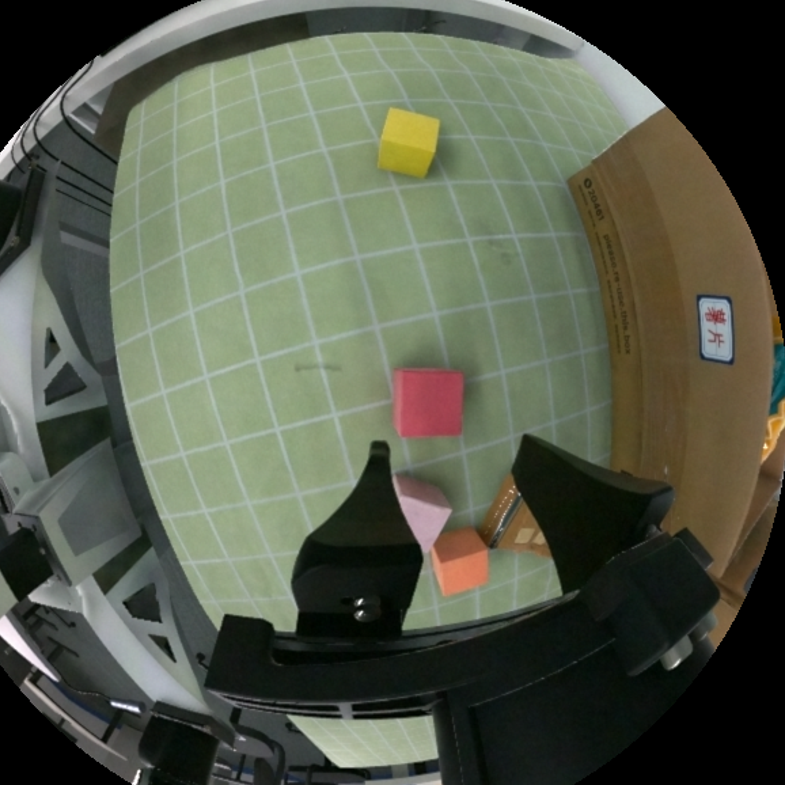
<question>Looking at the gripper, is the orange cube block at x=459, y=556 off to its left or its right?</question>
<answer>right</answer>
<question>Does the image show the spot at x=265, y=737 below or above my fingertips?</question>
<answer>below</answer>
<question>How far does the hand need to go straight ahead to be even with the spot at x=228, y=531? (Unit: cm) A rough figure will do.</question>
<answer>5 centimeters</answer>
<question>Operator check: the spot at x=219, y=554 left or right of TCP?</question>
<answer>left</answer>
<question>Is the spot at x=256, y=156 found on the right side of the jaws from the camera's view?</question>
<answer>no</answer>
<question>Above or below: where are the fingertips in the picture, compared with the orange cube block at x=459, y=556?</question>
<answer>above</answer>
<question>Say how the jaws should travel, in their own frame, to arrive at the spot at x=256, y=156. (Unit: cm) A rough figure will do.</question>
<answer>11 centimeters left / 17 centimeters up / 13 centimeters forward</answer>
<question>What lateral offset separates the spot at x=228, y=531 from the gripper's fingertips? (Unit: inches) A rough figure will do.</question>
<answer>5 inches left</answer>
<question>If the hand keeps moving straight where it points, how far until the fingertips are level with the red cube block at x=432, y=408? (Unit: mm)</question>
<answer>41 millimeters</answer>
